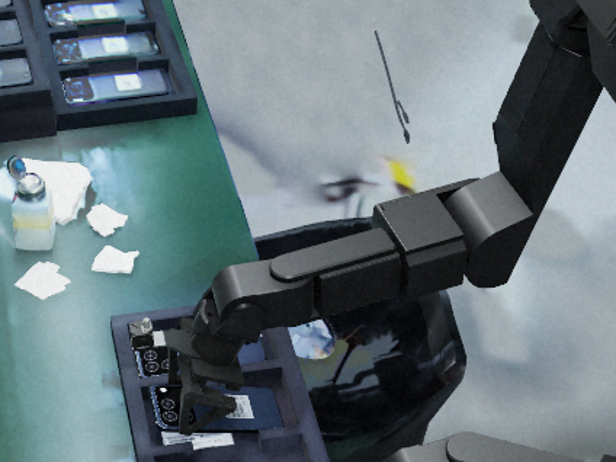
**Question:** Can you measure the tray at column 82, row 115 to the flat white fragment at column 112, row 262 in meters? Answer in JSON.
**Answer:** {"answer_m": 0.34}

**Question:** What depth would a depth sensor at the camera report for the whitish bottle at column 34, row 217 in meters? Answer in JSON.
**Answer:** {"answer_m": 2.02}

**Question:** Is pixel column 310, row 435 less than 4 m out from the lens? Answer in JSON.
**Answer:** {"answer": true}

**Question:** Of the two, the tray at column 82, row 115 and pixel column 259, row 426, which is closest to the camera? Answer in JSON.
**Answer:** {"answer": "pixel column 259, row 426"}

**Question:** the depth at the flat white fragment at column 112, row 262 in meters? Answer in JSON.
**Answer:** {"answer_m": 2.03}

